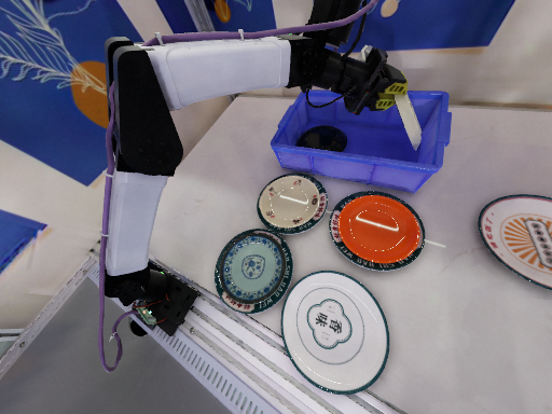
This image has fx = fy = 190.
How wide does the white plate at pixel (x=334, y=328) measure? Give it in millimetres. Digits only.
178

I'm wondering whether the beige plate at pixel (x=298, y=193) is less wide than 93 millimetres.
No

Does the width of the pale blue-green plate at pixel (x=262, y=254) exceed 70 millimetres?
Yes

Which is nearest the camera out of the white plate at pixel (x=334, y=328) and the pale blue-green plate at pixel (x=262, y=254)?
white plate

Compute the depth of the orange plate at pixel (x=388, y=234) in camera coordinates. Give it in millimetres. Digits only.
387

